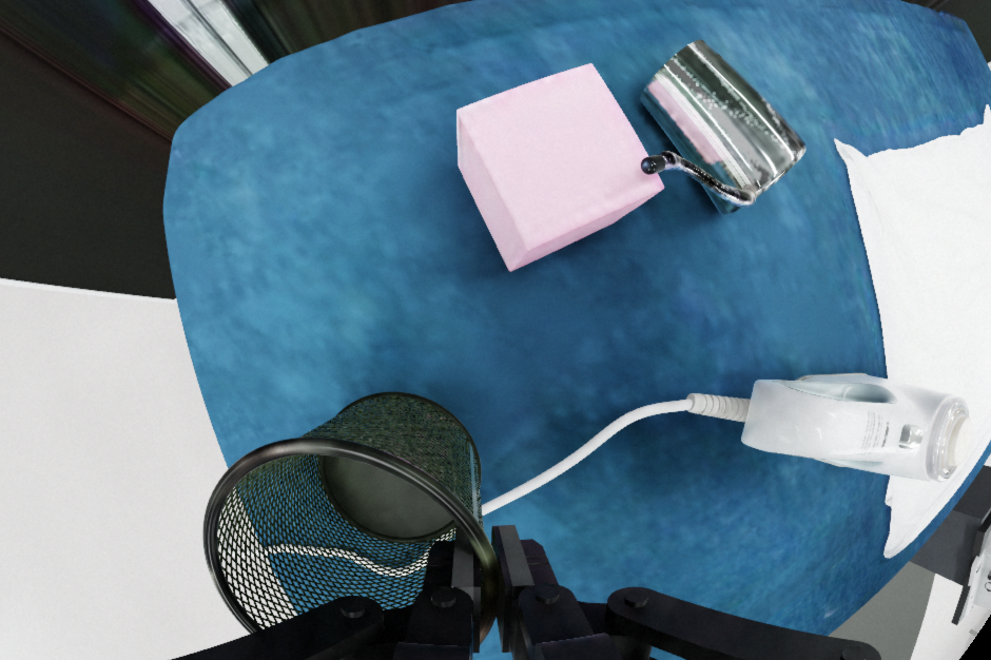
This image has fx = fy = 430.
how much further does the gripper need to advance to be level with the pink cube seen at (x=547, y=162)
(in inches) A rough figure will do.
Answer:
roughly 2 in
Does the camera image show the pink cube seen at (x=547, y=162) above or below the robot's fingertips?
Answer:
above
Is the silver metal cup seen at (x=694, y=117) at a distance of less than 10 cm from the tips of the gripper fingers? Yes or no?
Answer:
no
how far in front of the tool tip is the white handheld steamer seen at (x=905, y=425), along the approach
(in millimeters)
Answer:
roughly 28 mm
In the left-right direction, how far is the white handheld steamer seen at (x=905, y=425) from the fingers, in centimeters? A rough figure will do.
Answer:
right 24 cm
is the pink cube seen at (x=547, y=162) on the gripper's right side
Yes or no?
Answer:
yes
